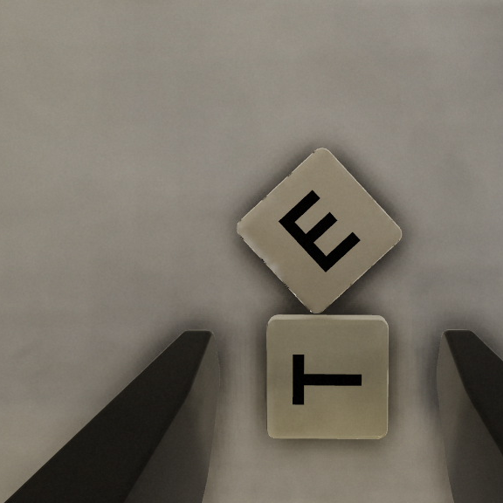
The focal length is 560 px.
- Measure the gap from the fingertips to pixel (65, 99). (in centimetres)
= 6.0
